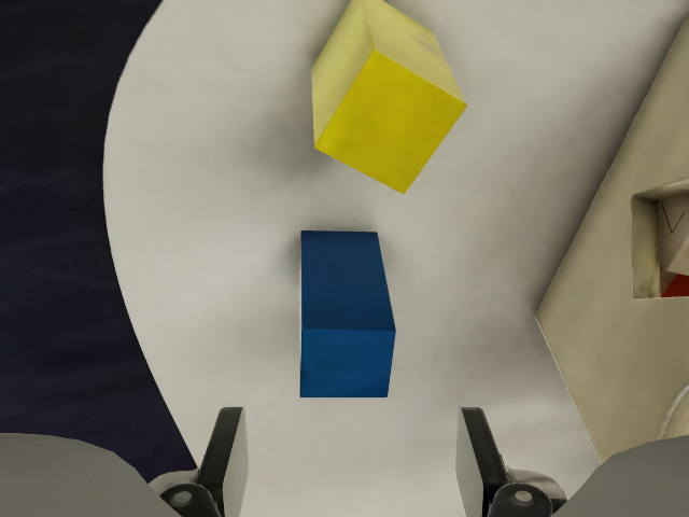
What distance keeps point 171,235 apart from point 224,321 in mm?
45

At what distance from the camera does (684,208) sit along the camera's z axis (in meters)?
0.219

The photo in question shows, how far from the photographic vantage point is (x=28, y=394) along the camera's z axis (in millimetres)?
1303

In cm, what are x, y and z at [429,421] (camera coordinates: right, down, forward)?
(4.0, 7.6, 31.7)

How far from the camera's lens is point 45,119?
1003mm

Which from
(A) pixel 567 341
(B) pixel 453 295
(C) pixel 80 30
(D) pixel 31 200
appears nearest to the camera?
(A) pixel 567 341

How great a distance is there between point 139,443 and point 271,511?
1140 mm

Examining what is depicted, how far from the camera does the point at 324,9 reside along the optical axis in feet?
0.696

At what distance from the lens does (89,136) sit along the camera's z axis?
1.021 m

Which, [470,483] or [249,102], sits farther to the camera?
[249,102]

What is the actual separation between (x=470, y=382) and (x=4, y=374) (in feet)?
3.940

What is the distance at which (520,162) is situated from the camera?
0.245m

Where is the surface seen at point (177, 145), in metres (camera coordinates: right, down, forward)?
(-0.058, -0.039, 0.235)

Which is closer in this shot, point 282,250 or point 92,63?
point 282,250

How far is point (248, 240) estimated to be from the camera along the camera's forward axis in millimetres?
258

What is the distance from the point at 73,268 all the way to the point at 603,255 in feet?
3.487

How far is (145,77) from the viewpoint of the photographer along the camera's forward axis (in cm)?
22.1
